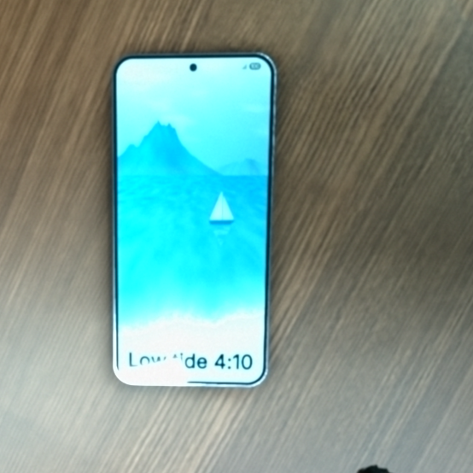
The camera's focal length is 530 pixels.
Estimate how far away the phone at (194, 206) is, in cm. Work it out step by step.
True size: about 14.7 cm
Edge pixels: (194, 53), (194, 385)
Size in the image = 385 - 53 = 332 px
Depth = focal length * true size / size in the image = 530 * 14.7 / 332 = 23.5 cm
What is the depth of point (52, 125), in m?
0.240
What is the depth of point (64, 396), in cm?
25.5
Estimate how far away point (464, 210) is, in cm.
24.0
